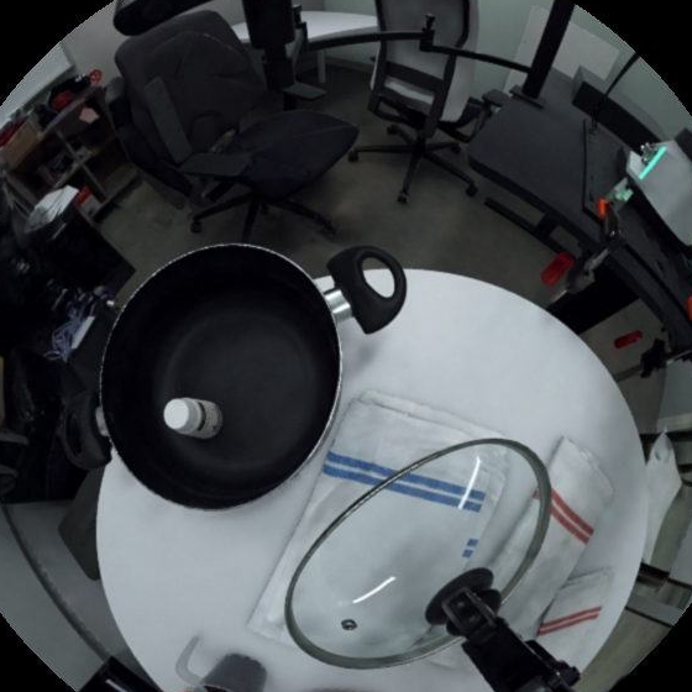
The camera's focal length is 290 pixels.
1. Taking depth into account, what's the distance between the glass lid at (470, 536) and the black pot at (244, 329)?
313 mm
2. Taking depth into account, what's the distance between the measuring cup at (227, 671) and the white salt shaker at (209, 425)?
310 mm
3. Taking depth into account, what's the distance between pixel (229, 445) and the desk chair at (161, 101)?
973 mm
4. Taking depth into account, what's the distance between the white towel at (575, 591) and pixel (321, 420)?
453 mm
